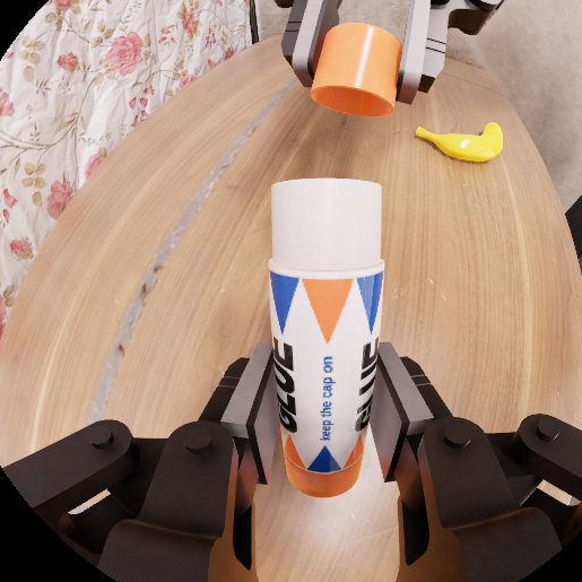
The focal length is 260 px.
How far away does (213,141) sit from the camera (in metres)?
0.301

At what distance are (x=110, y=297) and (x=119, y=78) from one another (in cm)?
39.0

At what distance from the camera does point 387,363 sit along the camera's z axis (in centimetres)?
6.2

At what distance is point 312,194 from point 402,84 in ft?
0.167

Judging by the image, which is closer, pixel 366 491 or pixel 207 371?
pixel 366 491

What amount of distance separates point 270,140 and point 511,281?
1.045ft

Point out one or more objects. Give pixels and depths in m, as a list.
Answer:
- banana (466, 144): 0.225 m
- orange cap (342, 83): 0.052 m
- glue stick (326, 271): 0.047 m

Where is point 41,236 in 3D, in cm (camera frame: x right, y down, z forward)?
(-39.6, -6.7, 26.8)

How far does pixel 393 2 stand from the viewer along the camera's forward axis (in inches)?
14.18

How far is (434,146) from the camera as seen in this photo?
264 millimetres

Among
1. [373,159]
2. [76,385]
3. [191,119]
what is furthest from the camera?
[191,119]

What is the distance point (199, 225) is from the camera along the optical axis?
0.242 m

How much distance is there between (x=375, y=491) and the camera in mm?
139

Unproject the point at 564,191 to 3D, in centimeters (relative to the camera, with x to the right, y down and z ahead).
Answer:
(115.9, -38.8, 59.1)

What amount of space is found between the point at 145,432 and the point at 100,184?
34.9 centimetres

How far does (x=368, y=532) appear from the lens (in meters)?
0.125

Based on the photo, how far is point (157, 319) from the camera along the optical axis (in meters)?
0.207

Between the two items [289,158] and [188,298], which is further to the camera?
[289,158]
